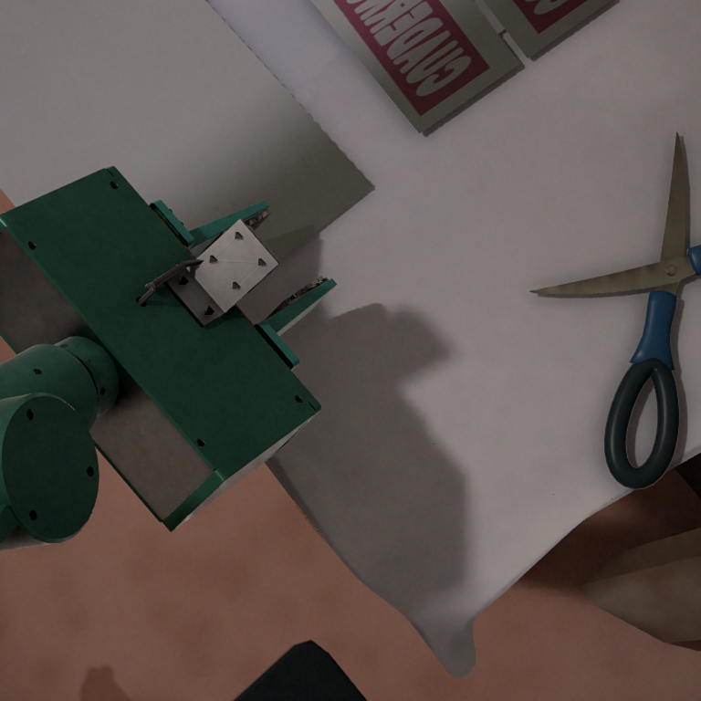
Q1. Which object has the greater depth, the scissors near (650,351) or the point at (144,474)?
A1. scissors near (650,351)

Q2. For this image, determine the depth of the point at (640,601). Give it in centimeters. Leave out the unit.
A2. 161.4

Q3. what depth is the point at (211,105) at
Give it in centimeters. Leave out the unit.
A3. 103.4

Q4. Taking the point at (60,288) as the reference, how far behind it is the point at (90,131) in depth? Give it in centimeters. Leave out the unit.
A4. 18.6

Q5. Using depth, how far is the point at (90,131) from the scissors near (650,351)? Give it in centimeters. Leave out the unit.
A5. 31.3

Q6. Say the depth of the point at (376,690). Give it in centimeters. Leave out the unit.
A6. 173.6

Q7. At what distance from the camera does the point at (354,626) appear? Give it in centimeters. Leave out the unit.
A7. 174.4

